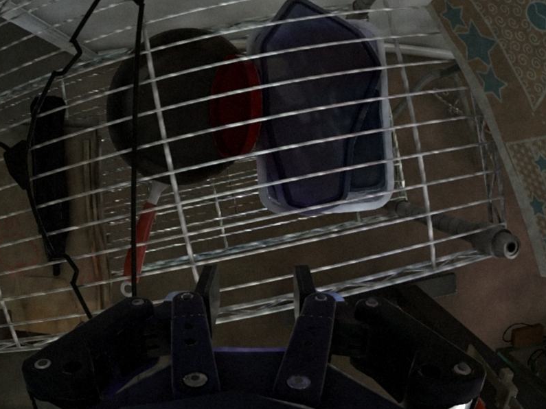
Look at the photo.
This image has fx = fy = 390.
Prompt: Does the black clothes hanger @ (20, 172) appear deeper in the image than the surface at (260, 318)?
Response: Nope.

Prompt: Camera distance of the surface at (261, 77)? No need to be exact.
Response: Somewhere near 21 in.

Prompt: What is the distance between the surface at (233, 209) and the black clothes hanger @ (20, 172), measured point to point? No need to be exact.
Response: Roughly 41 in.

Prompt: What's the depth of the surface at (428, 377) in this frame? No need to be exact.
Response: That's 4 in.

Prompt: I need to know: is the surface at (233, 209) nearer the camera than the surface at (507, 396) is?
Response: Nope.

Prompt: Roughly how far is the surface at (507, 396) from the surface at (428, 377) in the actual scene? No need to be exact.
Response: 22 in or so.

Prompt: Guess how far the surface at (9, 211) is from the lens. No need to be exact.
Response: I'd say 25 in.

